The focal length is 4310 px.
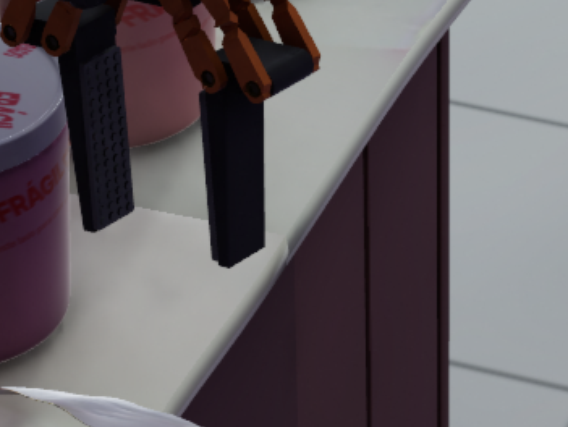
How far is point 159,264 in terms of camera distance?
1.803 m

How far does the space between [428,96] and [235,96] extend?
0.646 meters

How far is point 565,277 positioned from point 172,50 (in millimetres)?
1649

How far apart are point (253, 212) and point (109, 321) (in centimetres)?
30.8

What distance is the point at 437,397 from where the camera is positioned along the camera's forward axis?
2222 mm

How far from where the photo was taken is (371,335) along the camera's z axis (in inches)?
81.44

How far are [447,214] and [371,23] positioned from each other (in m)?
0.238

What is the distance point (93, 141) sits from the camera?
149.1 cm

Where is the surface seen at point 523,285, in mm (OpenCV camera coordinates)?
(192, 58, 3459)

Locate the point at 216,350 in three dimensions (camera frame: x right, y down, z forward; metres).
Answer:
(-0.028, 0.056, 1.763)

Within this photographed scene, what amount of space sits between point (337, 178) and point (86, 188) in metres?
0.375

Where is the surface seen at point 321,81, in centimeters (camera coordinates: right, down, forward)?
(1.6, -5.8, 190.9)

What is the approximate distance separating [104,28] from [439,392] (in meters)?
0.763

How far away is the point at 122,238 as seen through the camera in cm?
181.8

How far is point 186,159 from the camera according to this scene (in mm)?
1864

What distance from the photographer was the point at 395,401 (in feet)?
7.003

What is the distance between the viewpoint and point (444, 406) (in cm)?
223.0

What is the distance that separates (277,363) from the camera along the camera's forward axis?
1924 millimetres
